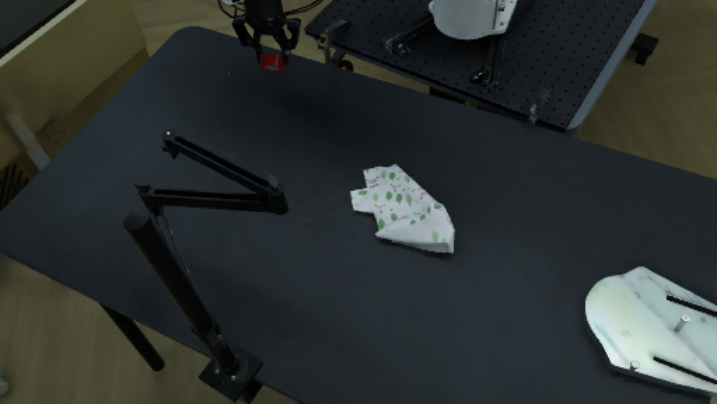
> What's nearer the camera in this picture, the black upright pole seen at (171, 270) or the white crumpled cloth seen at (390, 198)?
black upright pole
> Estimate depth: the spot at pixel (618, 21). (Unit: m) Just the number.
1.49
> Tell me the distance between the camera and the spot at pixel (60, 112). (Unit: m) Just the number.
2.29
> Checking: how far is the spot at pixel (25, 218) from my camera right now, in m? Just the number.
1.29
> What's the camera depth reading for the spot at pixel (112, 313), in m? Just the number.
1.58
